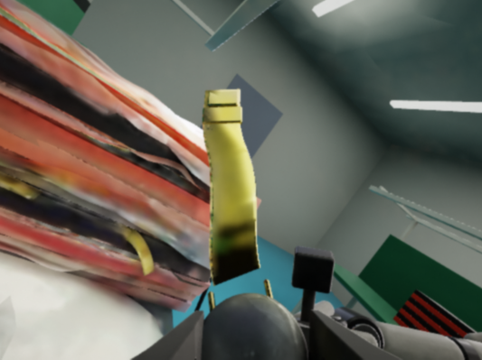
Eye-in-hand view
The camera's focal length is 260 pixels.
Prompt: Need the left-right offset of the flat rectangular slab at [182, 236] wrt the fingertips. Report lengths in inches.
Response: left: 4.2in

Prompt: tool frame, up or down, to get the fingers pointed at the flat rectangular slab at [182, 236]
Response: down

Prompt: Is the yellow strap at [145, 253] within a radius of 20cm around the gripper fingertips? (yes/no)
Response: no

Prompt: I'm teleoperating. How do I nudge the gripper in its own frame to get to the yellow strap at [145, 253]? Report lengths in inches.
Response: left: 6.4in, down: 4.4in, forward: 11.9in

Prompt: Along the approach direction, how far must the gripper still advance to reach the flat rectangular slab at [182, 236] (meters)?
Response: 0.321m

